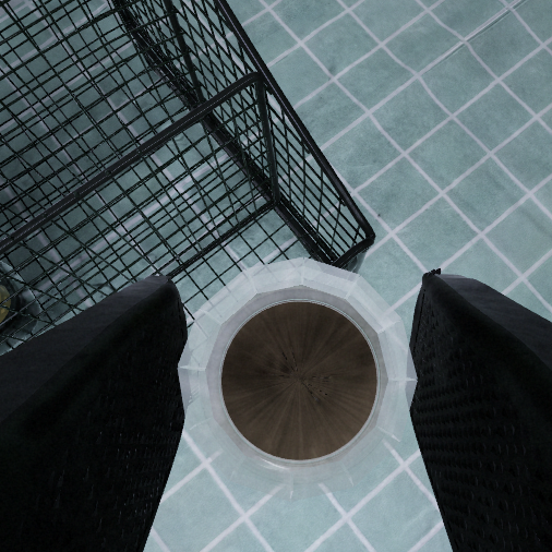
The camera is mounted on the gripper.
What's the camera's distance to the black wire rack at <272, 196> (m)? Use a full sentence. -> The black wire rack at <272, 196> is at a depth of 0.285 metres.
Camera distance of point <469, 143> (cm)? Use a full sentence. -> The range from the camera to point <469, 143> is 33.5 centimetres.
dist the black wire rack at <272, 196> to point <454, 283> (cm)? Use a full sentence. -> The distance of the black wire rack at <272, 196> from point <454, 283> is about 22.9 centimetres.
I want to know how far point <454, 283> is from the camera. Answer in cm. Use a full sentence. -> From where the picture was taken, point <454, 283> is about 6.2 centimetres away.
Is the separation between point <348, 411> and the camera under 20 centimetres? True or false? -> true
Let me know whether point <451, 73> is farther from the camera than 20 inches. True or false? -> false
